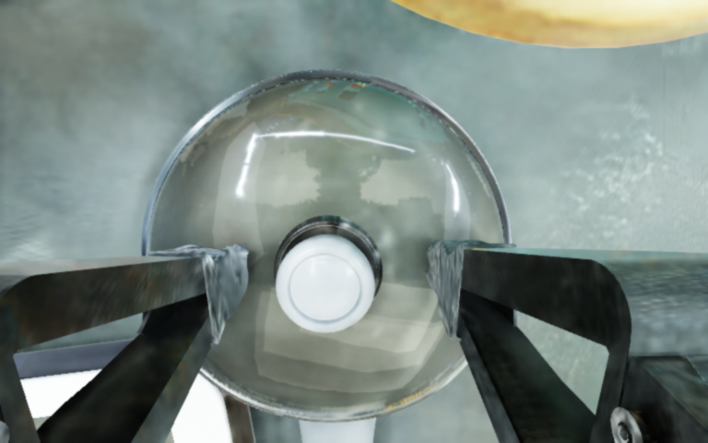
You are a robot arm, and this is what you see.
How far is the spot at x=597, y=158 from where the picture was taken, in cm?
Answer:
approximately 16.6 centimeters
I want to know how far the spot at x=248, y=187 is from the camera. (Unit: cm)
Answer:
approximately 11.9 centimeters
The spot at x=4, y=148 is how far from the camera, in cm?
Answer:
approximately 16.1 centimeters
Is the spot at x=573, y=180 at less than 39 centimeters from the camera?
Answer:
yes
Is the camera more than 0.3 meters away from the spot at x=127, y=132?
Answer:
no
